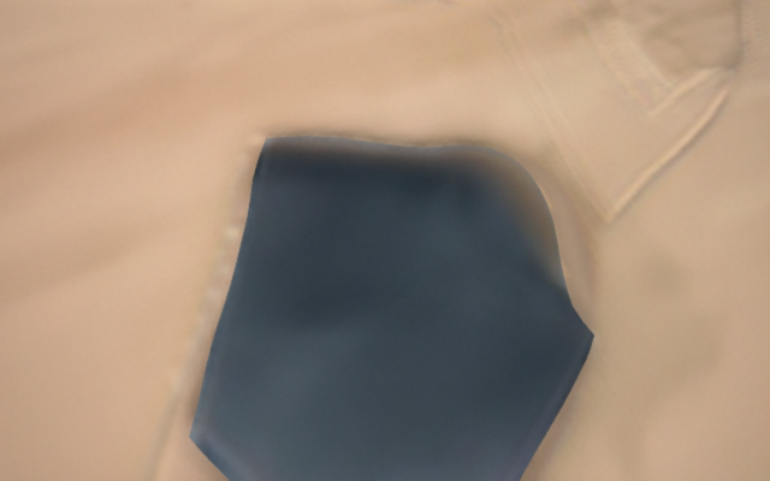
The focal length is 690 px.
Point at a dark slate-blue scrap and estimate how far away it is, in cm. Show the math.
Location: (348, 331)
Edges: (223, 305), (588, 327)
Apparent size = √((588 - 223)² + (327 - 305)²) = 366 px
Actual size ≈ 7.4 cm
Distance = focal length × actual size / apparent size = 690 × 7.4 / 366 = 14.0 cm
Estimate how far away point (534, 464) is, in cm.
13.3
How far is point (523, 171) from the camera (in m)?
0.16
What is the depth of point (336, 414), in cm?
12.8
